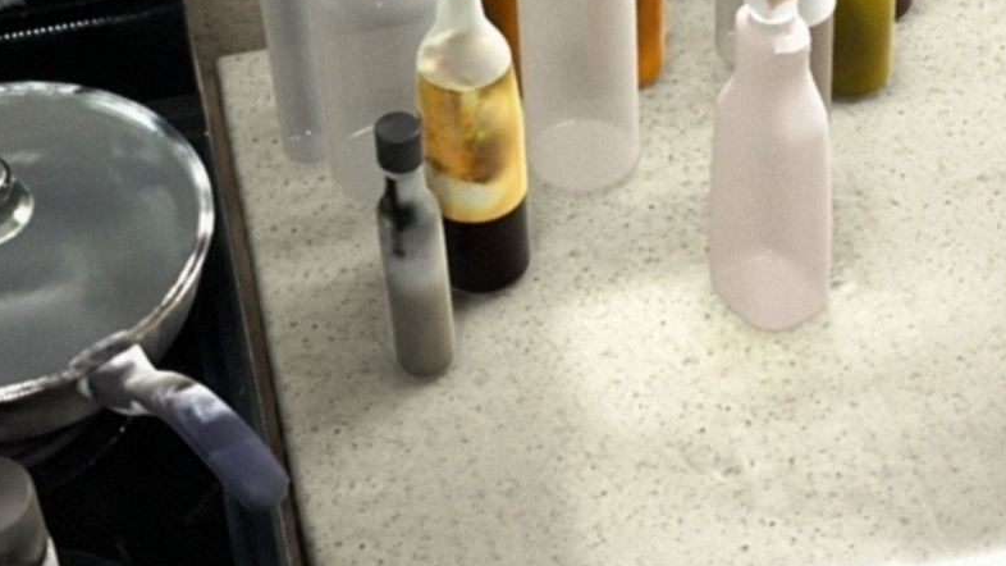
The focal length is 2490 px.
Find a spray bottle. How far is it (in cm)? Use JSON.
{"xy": [781, 161], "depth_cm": 141.3}
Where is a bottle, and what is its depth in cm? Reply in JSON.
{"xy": [471, 87], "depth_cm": 144.7}
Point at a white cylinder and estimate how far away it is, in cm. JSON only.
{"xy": [8, 544], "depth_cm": 116.1}
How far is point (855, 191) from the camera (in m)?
1.59
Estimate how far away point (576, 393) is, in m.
1.48
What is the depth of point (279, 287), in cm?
157.9
